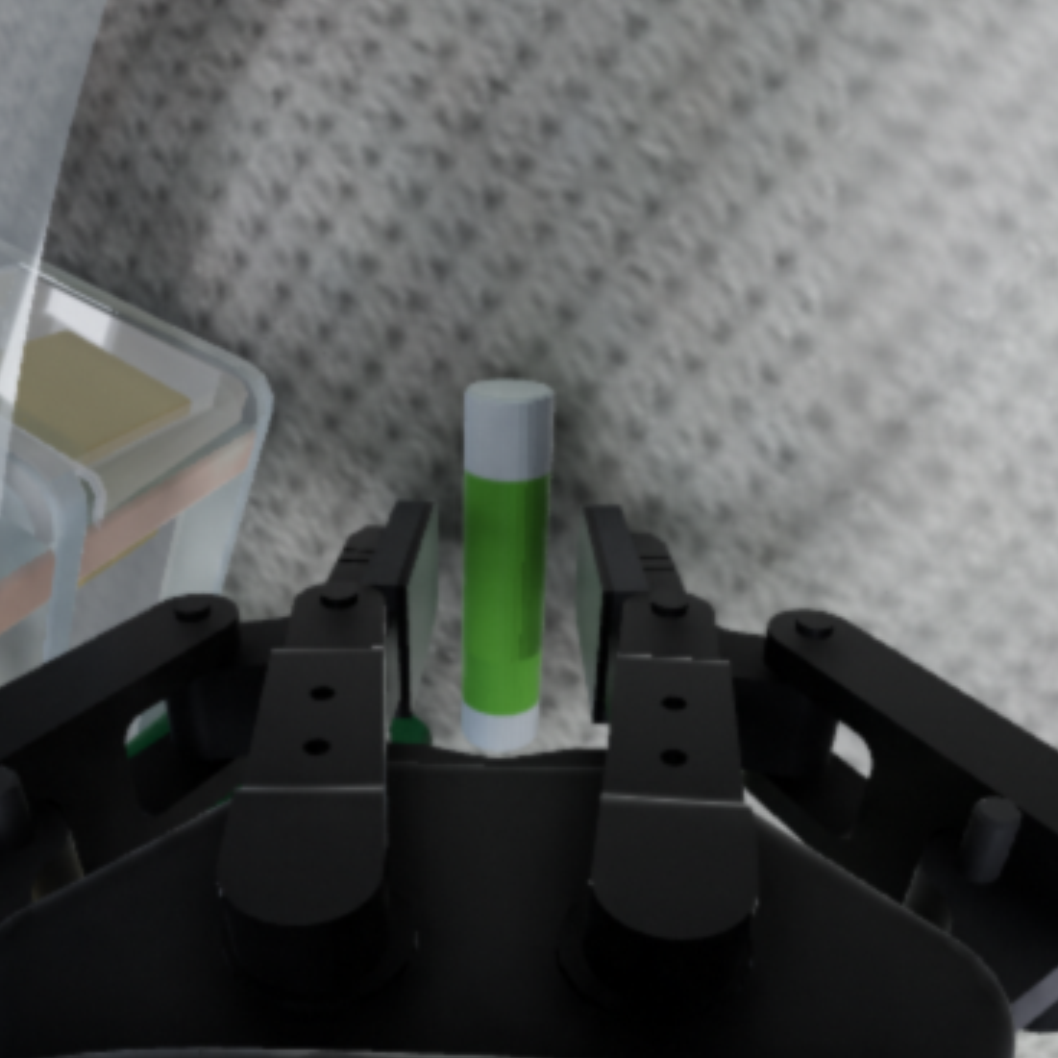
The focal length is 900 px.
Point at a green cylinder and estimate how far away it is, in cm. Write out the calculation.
Location: (500, 549)
Endpoints: (505, 662), (509, 380)
Size in the image = √((509 - 505)² + (662 - 380)²) = 282 px
Real size ≈ 5.2 cm
Distance = focal length · real size / size in the image = 900 · 5.2 / 282 = 16.6 cm
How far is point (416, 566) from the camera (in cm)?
13.0
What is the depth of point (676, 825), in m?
0.062
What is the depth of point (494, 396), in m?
0.150
